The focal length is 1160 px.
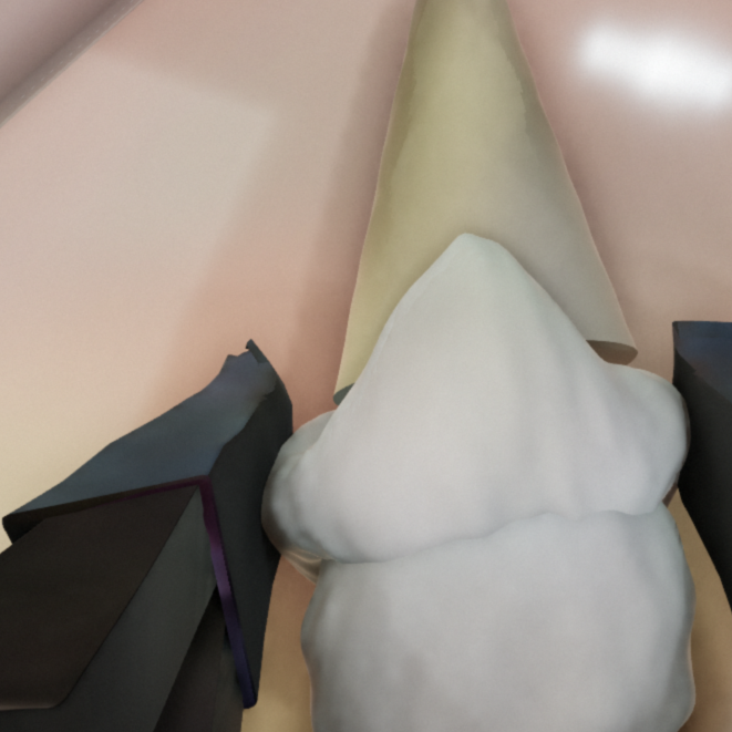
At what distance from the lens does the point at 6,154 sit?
14.9 centimetres

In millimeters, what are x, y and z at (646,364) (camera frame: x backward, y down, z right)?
(-139, 0, 34)

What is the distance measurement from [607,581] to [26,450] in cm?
7.9

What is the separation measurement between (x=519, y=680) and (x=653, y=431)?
0.083ft

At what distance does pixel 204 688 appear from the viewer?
0.095 m

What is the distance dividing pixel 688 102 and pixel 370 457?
7.5cm

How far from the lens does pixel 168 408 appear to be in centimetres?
14.3

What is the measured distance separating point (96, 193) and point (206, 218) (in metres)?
0.014

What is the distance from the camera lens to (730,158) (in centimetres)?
14.2

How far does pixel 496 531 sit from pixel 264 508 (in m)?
0.024

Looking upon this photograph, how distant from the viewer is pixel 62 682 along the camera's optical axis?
2.60 inches

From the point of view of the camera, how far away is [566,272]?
0.107 m

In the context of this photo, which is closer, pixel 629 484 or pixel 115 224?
pixel 629 484

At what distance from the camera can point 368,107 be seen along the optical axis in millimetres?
147

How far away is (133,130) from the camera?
14.8 centimetres

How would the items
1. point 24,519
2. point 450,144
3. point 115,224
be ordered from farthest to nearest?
1. point 115,224
2. point 450,144
3. point 24,519

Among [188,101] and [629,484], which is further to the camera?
[188,101]

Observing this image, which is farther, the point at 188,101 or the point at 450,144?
the point at 188,101

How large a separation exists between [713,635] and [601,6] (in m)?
0.079

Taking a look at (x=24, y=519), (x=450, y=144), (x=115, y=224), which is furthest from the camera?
(x=115, y=224)

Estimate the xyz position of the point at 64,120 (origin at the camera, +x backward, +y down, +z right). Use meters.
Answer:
(-0.149, -0.031, -0.038)

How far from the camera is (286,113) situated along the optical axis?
0.483 feet

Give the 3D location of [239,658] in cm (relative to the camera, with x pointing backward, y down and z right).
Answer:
(-10.1, 2.5, -1.1)
